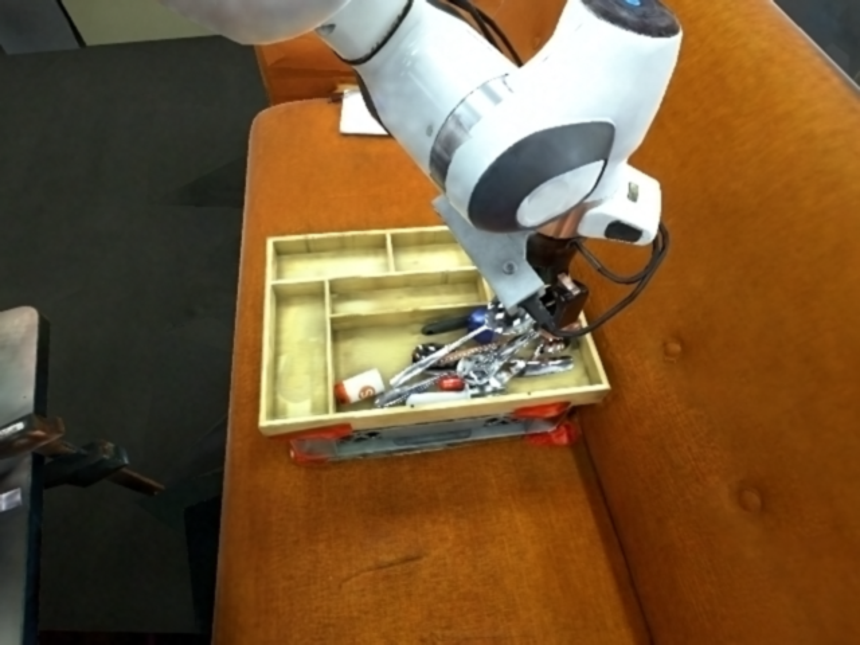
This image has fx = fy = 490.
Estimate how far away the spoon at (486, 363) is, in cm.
67.1
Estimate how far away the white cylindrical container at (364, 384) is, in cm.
61.2
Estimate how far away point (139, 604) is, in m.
1.004
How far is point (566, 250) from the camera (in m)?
0.465
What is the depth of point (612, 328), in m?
0.693
